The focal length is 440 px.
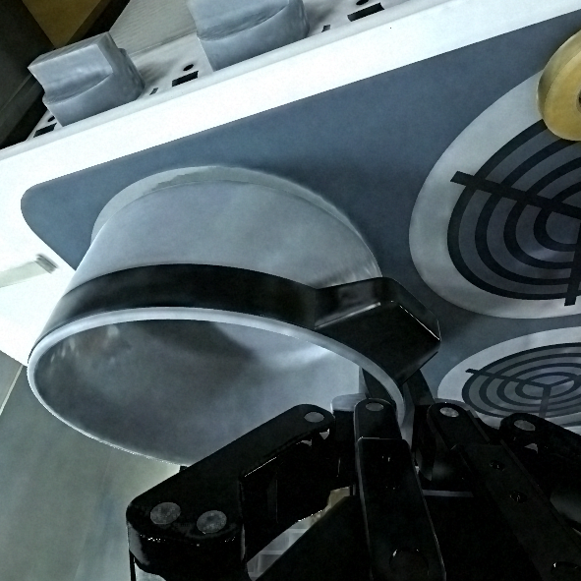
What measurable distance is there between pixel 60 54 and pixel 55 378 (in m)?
0.123

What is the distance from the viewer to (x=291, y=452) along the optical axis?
0.105 metres

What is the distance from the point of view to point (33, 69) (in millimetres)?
180

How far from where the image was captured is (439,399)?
5.47 inches

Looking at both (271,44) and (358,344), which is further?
(271,44)

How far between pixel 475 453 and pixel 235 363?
148mm

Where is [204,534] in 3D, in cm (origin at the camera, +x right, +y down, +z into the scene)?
(-1.5, 4.4, 7.6)

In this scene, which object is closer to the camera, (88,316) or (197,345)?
(88,316)

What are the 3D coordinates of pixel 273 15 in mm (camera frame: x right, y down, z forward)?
(-6, -90, 151)

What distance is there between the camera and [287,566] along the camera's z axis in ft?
0.235

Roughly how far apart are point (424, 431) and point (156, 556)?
0.079m

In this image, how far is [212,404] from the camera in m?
0.212

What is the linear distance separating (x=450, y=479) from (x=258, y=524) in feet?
0.156

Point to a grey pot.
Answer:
(135,371)

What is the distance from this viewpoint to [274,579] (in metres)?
0.069

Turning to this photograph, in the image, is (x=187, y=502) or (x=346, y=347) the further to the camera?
(x=346, y=347)

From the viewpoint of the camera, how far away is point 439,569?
0.064 metres

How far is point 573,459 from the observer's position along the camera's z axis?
0.101 m
